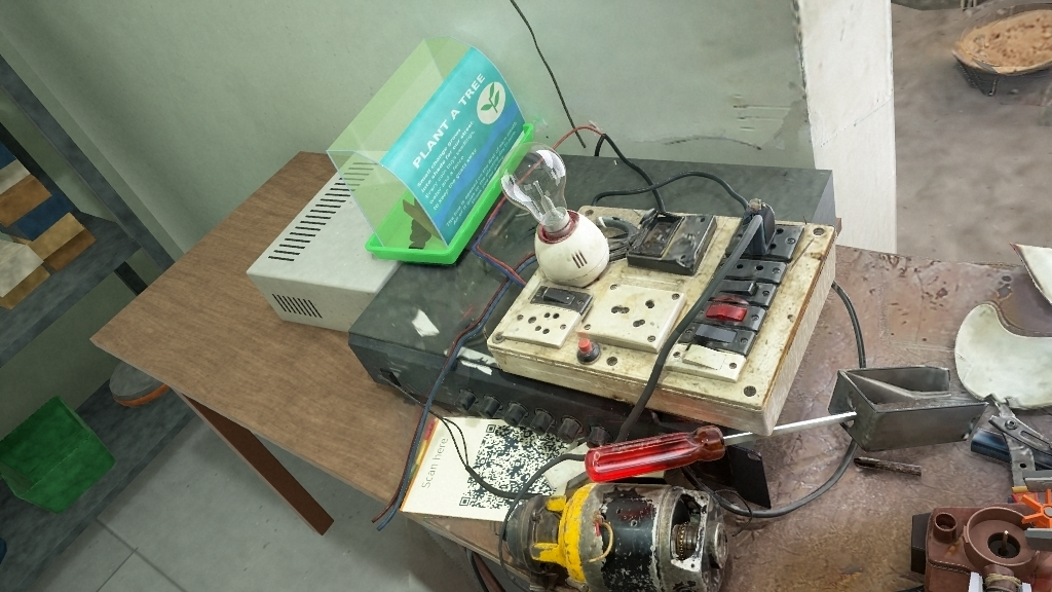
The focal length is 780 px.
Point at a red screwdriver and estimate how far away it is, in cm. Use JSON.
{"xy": [663, 453], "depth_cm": 59.7}
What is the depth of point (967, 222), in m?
1.950
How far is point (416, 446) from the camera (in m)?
0.802
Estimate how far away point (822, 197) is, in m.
0.795
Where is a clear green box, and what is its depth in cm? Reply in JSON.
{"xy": [439, 157], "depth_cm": 89.7}
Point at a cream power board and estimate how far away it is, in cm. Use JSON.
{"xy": [609, 305], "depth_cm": 69.2}
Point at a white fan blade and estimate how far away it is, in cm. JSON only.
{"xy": [1005, 367], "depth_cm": 68.7}
